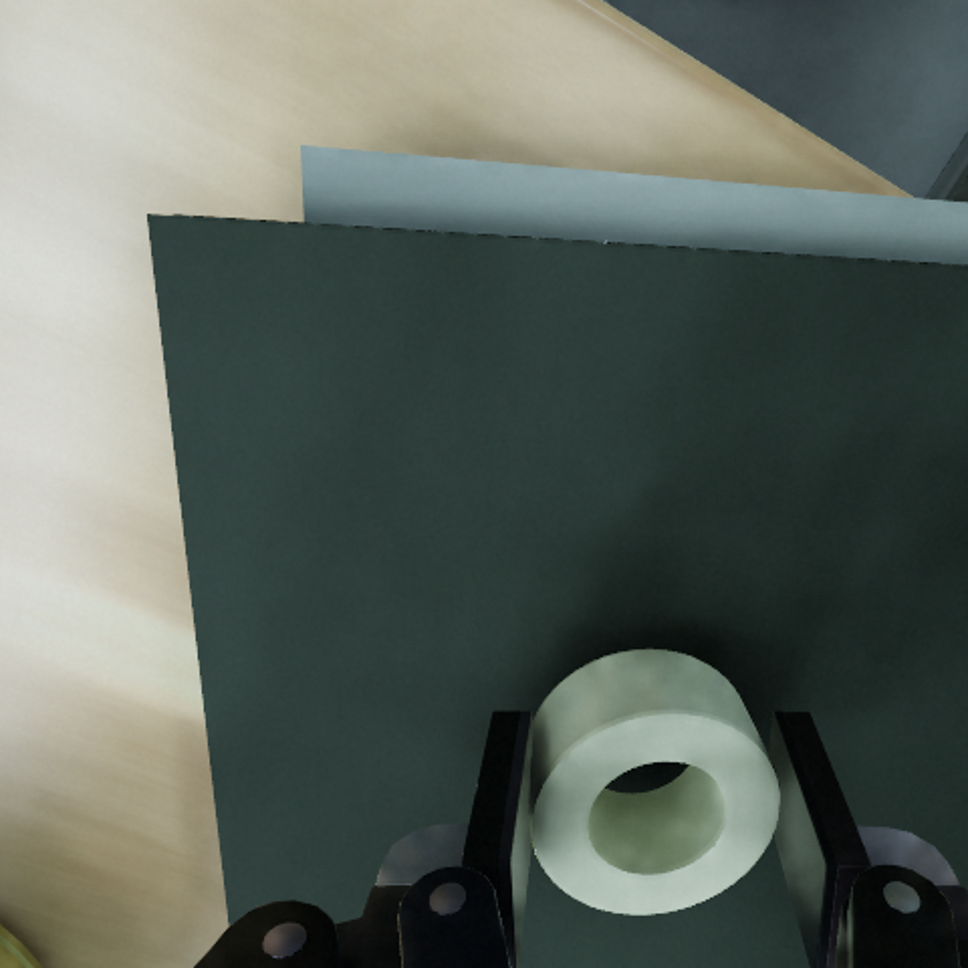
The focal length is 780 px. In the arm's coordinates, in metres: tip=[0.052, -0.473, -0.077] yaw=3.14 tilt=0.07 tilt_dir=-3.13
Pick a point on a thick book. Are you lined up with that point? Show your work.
Thick book: at (378, 198)
Where the gripper would land: (639, 703)
Offset right in the picture ~ -0.046 m
Offset up in the picture ~ 0.097 m
Picture right, in the arm's axes = (cos(yaw), sin(yaw)) = (cos(3.14), sin(3.14)) = (-1.000, 0.002)
Picture up, in the arm's axes = (-sin(yaw), cos(yaw)) = (-0.002, -1.000)
Move = offset right * picture right + offset up * picture up = -0.046 * (-1.000, 0.002) + 0.097 * (-0.002, -1.000) = (0.046, -0.097) m
Goal = tip + move = (0.052, -0.473) + (0.046, -0.097) = (0.098, -0.570) m
Length of the move = sqrt(0.046**2 + (-0.097)**2) = 0.107 m
Lined up (within 0.02 m)? 0.107 >= 0.02, so no
